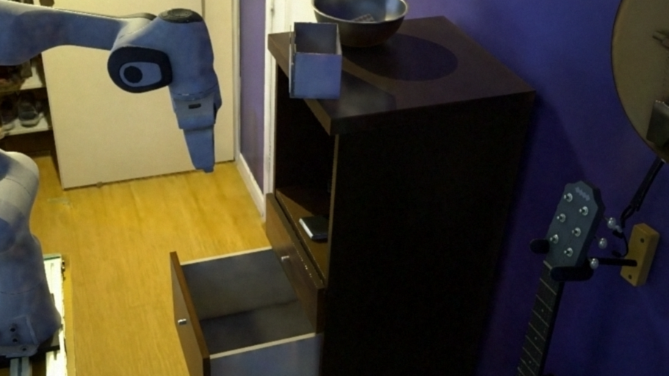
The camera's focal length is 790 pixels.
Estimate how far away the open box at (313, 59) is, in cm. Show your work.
Actual size: about 9.0 cm
Edges: (289, 59), (342, 61)
Size in the image = sqrt((342 - 289)^2 + (61 - 59)^2) = 53 px
Depth = focal length * actual size / size in the image = 790 * 9.0 / 53 = 134.2 cm
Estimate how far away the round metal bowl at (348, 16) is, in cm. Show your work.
Actual size: about 17.4 cm
Edges: (315, 16), (404, 16)
Size in the image = 404 - 315 = 89 px
Depth = focal length * actual size / size in the image = 790 * 17.4 / 89 = 154.4 cm
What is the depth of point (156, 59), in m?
1.308
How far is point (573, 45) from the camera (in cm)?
136.1
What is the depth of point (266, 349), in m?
1.634
